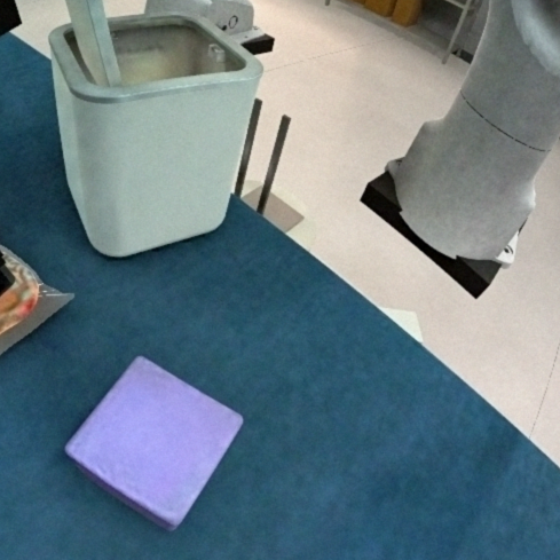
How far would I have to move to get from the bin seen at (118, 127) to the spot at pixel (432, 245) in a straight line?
about 12.7 inches

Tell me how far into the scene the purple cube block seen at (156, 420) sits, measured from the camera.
about 8.2 inches

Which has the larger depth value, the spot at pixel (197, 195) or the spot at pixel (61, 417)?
the spot at pixel (197, 195)

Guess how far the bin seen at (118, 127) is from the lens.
about 9.3 inches

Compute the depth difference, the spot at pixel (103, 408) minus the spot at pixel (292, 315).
about -6.1 inches

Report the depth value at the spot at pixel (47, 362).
about 10.9 inches

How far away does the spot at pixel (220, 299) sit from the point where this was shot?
about 13.8 inches

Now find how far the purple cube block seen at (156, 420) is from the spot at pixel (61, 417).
about 3.9 inches

